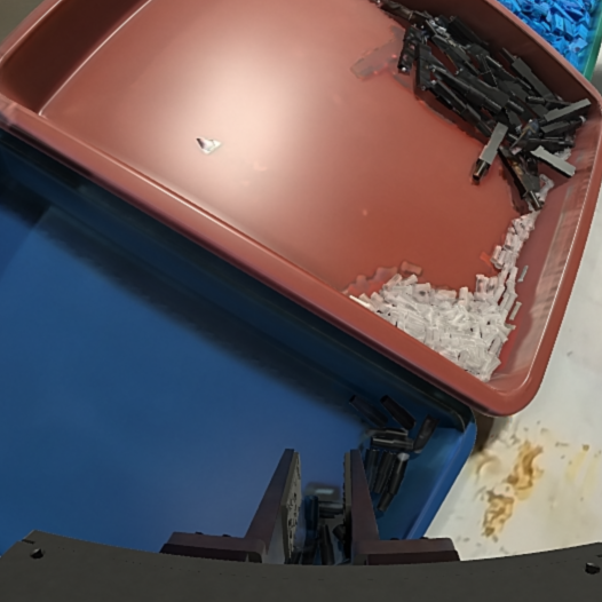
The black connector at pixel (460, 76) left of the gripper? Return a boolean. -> false
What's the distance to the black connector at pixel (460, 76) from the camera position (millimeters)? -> roughly 274 mm
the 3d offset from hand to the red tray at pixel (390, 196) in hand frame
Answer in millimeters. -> 37 mm right, 130 mm up, 100 mm forward
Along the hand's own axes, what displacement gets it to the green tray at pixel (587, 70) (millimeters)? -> 215 mm right, 263 mm up, 156 mm forward
